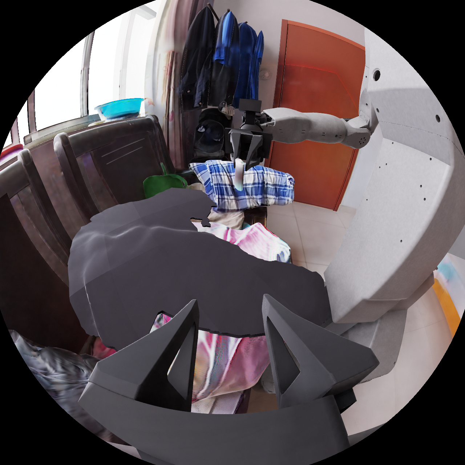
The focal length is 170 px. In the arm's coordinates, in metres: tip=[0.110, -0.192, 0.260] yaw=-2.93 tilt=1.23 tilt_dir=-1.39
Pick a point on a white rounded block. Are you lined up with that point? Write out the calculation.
White rounded block: at (239, 166)
Going straight down, the gripper lands at: (222, 350)
Offset right in the image ≈ 0.021 m
Offset up in the image ≈ 0.236 m
Image right, in the arm's axes = (cos(yaw), sin(yaw)) = (cos(-2.93), sin(-2.93)) = (-0.978, -0.210)
Image up, in the arm's axes = (-sin(yaw), cos(yaw)) = (0.210, -0.978)
Move = offset right × image right + offset up × image up = 0.021 × (-0.978, -0.210) + 0.236 × (0.210, -0.978) = (0.029, -0.235) m
Goal = tip + move = (0.110, -0.192) + (0.029, -0.235) = (0.139, -0.427) m
Distance to move = √(0.029² + (-0.235)²) = 0.237 m
Lined up (within 0.02 m)? 0.237 ≥ 0.02, so no
